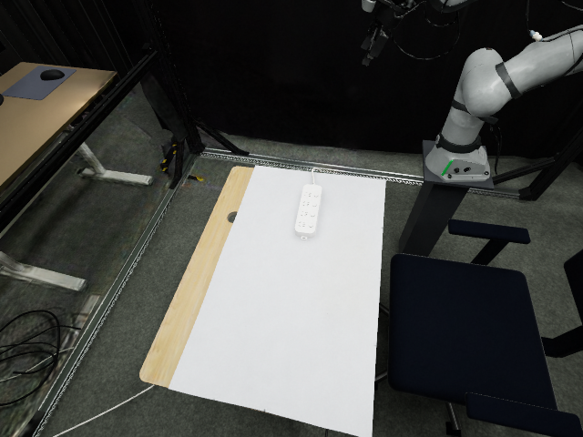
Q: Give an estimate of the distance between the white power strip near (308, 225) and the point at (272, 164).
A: Approximately 121cm.
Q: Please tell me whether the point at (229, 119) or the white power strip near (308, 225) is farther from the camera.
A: the point at (229, 119)
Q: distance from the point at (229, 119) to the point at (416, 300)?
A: About 175cm apart.
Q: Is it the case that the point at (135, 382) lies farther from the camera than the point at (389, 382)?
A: Yes
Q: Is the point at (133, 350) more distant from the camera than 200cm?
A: No
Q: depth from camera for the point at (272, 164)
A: Depth: 216cm.
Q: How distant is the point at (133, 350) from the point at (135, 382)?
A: Approximately 15cm.
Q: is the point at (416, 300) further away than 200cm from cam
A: No
